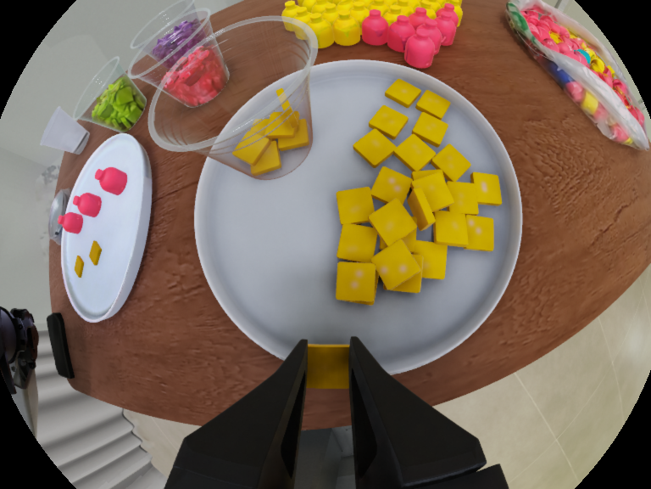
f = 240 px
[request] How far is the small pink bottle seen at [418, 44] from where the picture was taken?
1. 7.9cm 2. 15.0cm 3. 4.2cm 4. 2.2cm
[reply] 2
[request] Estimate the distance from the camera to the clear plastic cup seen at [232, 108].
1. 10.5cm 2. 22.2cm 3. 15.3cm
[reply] 3
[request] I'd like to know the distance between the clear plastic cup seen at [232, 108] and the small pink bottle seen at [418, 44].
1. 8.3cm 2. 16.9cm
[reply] 2
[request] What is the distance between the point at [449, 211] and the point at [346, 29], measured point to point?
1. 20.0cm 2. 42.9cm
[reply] 1
